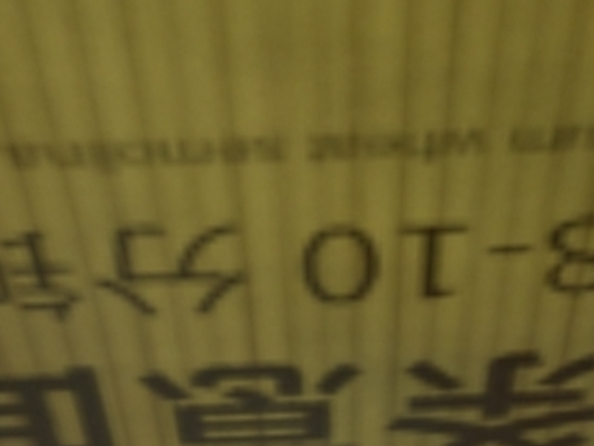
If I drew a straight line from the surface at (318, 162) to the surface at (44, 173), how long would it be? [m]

0.013 metres

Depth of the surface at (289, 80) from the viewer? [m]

0.062 metres

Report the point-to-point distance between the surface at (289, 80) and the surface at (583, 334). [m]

0.025 metres

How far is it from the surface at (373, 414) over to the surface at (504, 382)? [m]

0.008 metres

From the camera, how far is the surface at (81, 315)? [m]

0.075 metres

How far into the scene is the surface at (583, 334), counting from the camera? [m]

0.077 metres

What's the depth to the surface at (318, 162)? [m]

0.066 metres

